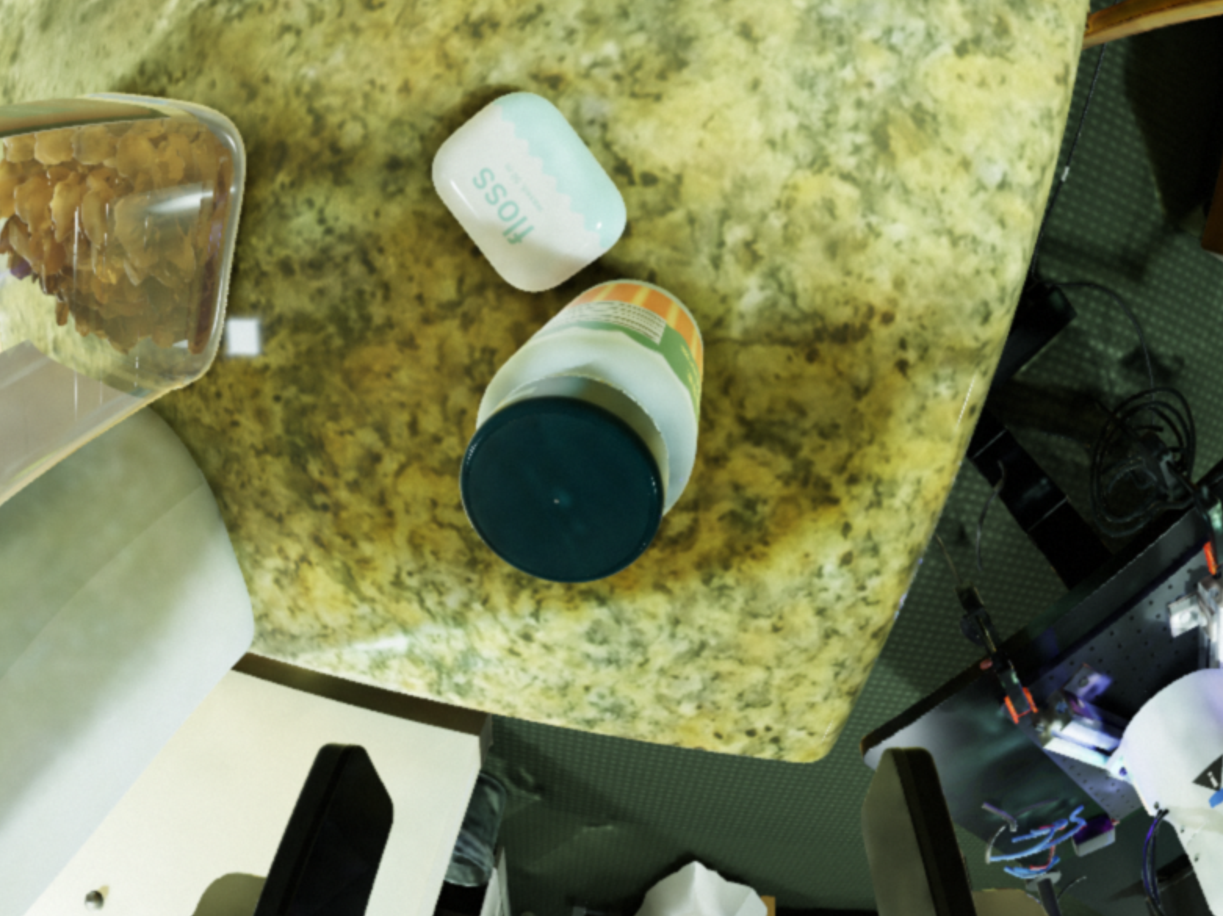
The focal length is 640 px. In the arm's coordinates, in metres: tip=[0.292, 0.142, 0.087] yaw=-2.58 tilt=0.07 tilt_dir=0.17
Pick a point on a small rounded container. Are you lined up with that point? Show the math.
Small rounded container: at (528, 182)
Where the gripper would land: (672, 433)
Offset right in the image ~ -0.039 m
Offset up in the image ~ 0.087 m
Image right, in the arm's axes = (cos(yaw), sin(yaw)) = (cos(-2.58), sin(-2.58)) = (-0.846, -0.533)
Image up, in the arm's axes = (-sin(yaw), cos(yaw)) = (0.533, -0.846)
Move = offset right * image right + offset up * image up = -0.039 * (-0.846, -0.533) + 0.087 * (0.533, -0.846) = (0.079, -0.053) m
Goal = tip + move = (0.292, 0.142) + (0.079, -0.053) = (0.371, 0.089) m
Distance to move = sqrt(0.079**2 + (-0.053)**2) = 0.095 m
Lined up (within 0.02 m)? 0.095 >= 0.02, so no
